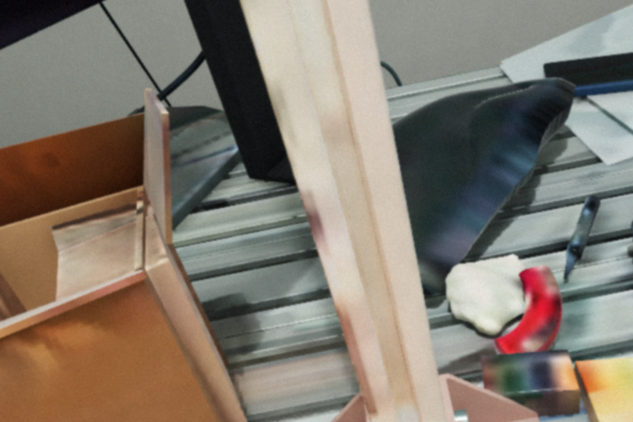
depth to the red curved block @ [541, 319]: 33 cm
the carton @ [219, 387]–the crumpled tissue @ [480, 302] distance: 15 cm
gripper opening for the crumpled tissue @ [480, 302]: 4 cm
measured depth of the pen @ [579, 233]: 39 cm
